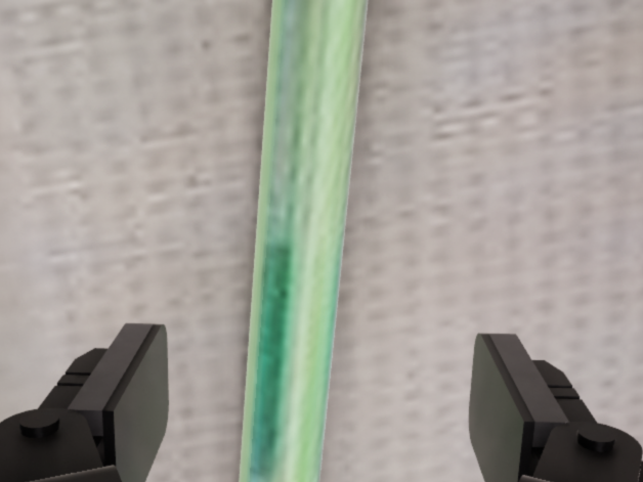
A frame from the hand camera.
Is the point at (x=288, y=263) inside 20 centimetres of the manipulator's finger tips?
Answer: yes
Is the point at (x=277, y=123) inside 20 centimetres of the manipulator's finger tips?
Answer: yes
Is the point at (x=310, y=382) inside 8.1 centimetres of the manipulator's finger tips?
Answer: no
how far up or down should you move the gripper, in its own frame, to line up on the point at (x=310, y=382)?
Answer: 4.4 centimetres down
